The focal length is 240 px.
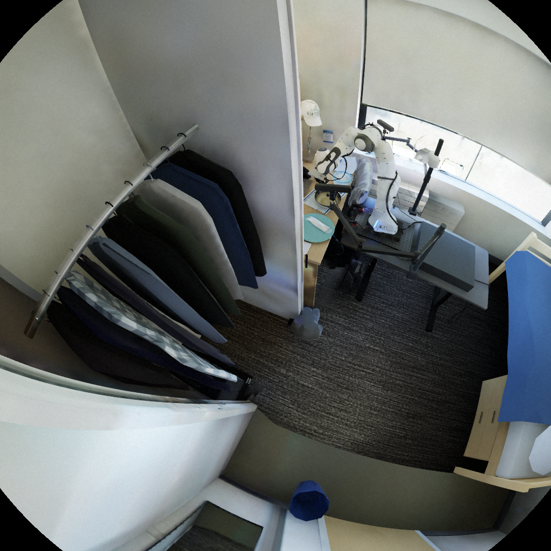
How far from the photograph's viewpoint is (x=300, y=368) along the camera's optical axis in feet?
6.22

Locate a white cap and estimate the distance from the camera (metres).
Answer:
(314,120), 1.578 metres

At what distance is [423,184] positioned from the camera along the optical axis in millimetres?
1390

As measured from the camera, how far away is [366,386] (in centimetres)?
175.3

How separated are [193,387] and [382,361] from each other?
152.0cm

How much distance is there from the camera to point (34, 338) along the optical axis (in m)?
0.38

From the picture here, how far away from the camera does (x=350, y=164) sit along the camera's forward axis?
1.92m

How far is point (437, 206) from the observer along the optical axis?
1.93 meters

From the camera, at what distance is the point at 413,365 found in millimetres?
1771

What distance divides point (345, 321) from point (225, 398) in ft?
4.06

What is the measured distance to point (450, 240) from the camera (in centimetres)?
139.2

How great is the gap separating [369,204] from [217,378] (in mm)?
1633

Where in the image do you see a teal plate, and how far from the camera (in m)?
[318,237], 1.586 m

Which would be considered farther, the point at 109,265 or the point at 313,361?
the point at 313,361

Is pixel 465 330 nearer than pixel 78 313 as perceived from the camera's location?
No

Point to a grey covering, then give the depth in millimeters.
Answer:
(358, 190), 1683 millimeters

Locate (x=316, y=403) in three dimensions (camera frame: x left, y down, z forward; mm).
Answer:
(-329, 1039, 1733)

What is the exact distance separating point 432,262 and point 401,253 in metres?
0.56

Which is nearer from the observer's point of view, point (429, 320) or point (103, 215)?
point (103, 215)

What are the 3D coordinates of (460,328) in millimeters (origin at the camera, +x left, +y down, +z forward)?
(-1839, 527, 1852)
